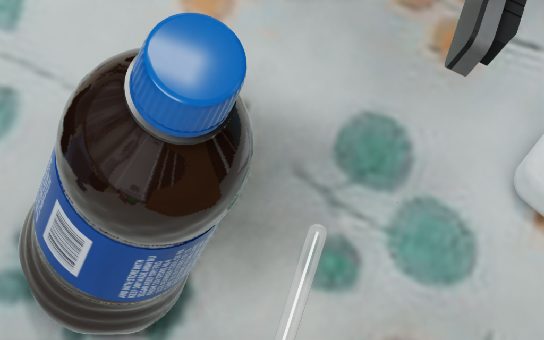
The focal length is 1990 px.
distance camera the cola bottle located at (123, 182)
Roughly is fine. Spell it out.
fifty-seven centimetres
Find the distance between the clear thin stick located at (295, 310) and the cola bottle located at (123, 182). Roughly is fine. Spell it out.
fourteen centimetres
Give me the range from the camera to the surface at (213, 316). Roughly is fine. Spell it out.
sixty-nine centimetres
